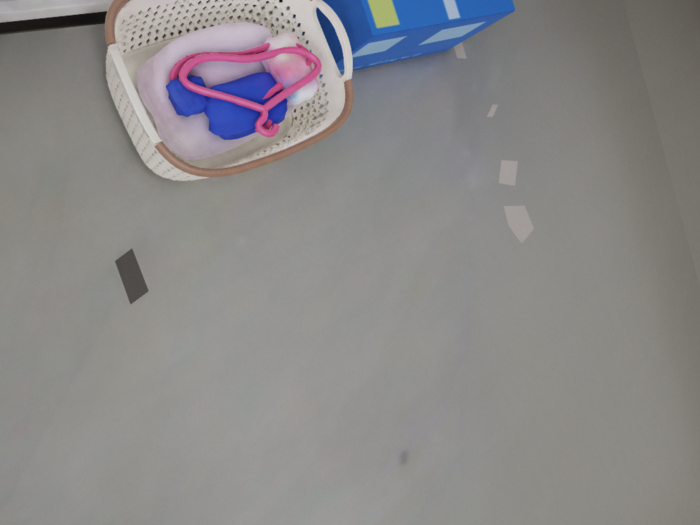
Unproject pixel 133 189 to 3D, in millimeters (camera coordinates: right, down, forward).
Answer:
(-290, -98, 778)

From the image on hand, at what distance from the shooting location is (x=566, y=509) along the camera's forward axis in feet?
3.83

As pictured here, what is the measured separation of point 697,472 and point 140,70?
4.961 ft

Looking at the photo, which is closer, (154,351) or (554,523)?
(154,351)

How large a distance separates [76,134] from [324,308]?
1.398ft

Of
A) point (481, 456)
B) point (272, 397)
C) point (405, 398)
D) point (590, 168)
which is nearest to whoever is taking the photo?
point (272, 397)

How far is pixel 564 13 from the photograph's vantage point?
1.29 meters

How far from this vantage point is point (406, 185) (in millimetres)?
1021

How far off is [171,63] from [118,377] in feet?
1.33

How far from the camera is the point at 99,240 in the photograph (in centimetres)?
75.0

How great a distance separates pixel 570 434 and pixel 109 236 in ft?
3.16

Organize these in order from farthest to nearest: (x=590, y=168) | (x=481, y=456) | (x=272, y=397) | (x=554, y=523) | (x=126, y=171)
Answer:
(x=590, y=168), (x=554, y=523), (x=481, y=456), (x=272, y=397), (x=126, y=171)

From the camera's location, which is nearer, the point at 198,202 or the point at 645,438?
the point at 198,202

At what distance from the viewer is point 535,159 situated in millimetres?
1204

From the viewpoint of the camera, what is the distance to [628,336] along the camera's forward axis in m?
1.32

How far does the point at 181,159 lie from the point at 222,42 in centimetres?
18.7

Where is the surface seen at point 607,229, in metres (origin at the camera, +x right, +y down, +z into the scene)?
(0.580, -0.074, 1.312)

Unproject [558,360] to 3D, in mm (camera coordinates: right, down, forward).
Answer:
(427, 200, 1192)

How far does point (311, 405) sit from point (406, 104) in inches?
21.44

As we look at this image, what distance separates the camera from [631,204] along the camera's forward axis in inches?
53.85

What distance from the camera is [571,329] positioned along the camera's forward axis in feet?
4.01

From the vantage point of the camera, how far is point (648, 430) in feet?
4.37

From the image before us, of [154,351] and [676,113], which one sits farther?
[676,113]
